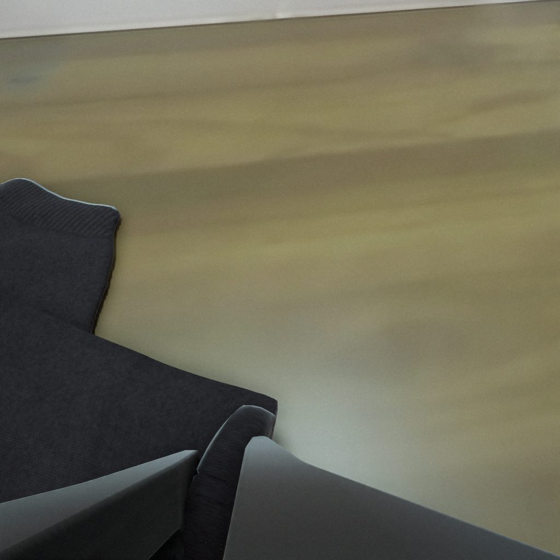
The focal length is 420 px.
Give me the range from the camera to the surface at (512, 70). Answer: around 25.0 cm
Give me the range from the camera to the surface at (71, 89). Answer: around 24.0 cm
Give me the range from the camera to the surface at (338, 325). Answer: around 13.6 cm
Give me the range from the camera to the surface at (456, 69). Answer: around 25.1 cm
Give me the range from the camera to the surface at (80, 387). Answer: around 9.9 cm
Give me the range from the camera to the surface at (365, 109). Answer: around 22.3 cm
